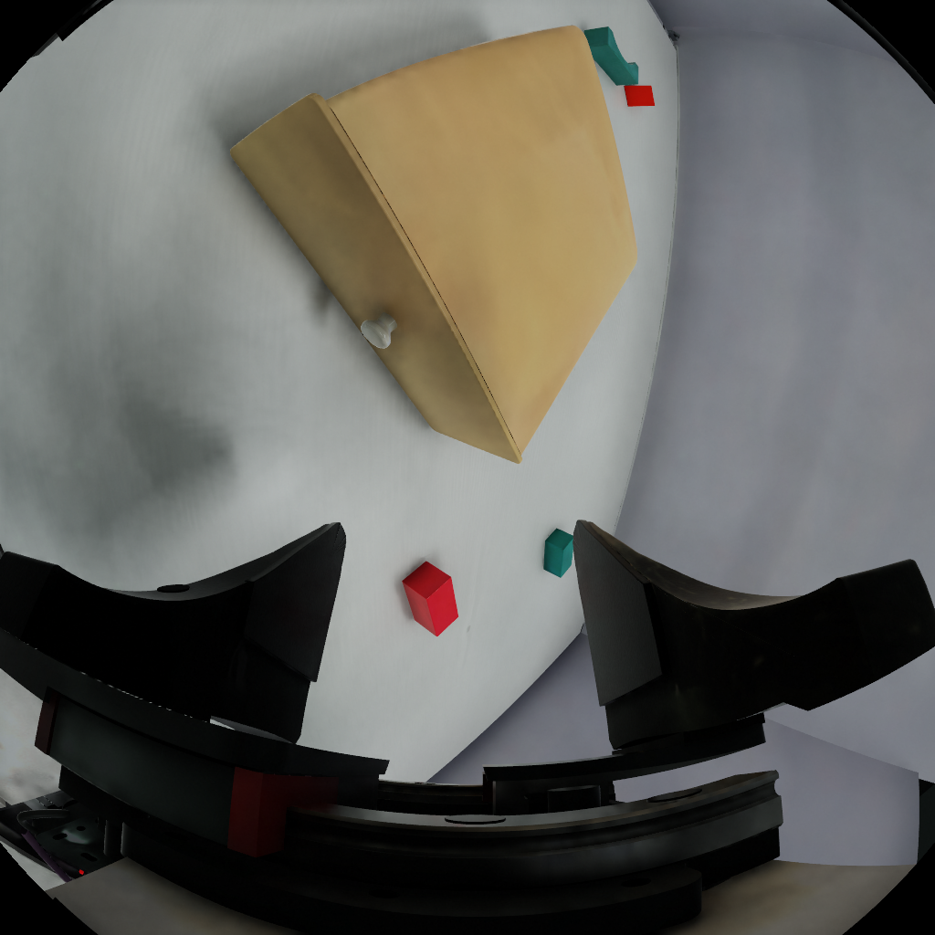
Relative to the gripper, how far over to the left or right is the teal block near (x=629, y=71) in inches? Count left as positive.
-6.1

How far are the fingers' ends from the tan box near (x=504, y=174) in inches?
5.3

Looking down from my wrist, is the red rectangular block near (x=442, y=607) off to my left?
yes

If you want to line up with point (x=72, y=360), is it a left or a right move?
left

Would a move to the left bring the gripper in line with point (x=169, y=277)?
yes

